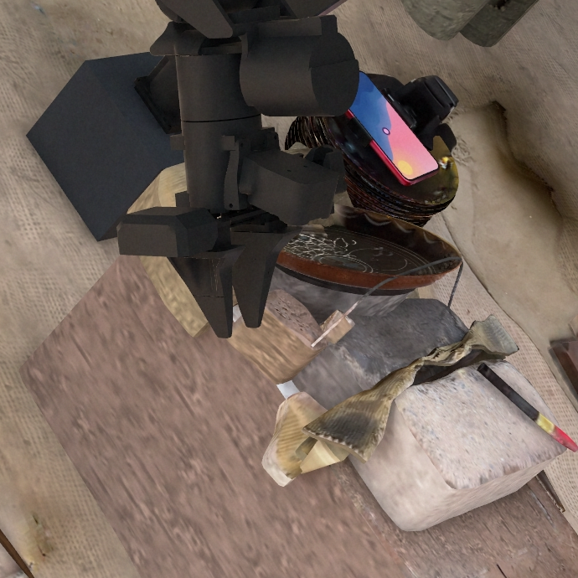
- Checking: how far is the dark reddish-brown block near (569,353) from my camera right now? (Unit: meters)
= 2.50
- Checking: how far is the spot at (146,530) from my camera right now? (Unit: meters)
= 1.80
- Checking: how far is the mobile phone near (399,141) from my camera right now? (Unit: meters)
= 2.30
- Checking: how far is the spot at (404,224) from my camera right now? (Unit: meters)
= 1.83
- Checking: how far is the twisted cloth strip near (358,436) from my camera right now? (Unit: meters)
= 1.60
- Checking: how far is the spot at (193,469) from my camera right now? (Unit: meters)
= 1.75
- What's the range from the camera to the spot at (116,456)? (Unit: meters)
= 1.81
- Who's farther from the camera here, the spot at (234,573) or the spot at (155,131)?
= spot at (155,131)
